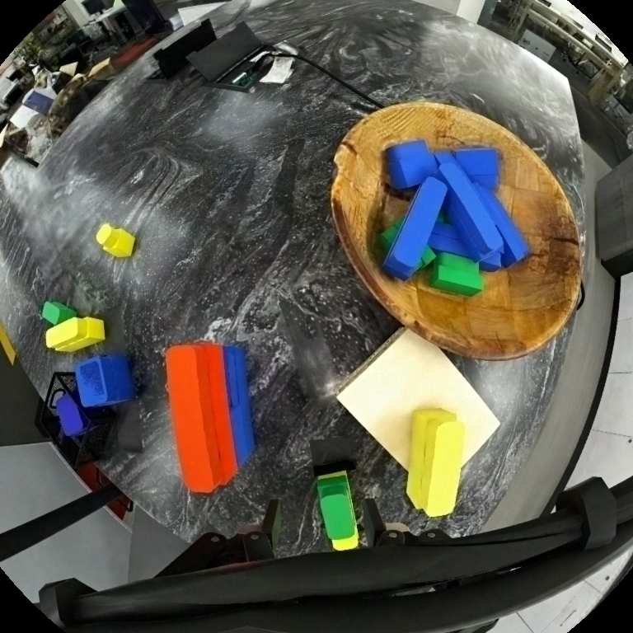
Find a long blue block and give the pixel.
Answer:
(480, 222)

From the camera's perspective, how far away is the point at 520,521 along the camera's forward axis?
3.531 feet

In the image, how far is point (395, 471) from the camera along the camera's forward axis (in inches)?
11.94

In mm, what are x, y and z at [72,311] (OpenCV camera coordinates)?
(-415, -9, 346)

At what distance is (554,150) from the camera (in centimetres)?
37.7

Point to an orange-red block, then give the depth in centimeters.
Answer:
(202, 408), 19.5 centimeters

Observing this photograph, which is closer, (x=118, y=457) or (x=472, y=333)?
(x=472, y=333)

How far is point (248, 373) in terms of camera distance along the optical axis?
1.080ft

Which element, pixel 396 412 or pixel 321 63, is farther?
pixel 321 63

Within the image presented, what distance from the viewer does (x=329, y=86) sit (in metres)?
0.405

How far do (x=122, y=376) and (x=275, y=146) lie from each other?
412mm

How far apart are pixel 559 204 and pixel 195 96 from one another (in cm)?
69.2

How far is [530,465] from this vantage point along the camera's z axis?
1142 millimetres

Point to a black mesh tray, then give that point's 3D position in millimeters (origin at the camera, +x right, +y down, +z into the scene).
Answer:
(110,414), at (-301, 144, 310)

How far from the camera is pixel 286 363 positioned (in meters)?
0.330

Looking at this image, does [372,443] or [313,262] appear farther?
[313,262]

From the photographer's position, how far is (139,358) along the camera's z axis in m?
0.336

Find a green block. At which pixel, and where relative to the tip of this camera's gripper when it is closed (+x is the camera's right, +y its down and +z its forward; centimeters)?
(459,279), offset (16.7, -16.8, 15.3)

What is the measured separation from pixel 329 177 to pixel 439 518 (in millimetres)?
511

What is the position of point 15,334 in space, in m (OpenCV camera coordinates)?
(-0.666, 0.039, 0.353)

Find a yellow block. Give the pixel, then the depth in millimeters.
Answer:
[429,462], 202 millimeters

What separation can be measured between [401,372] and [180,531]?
392 mm
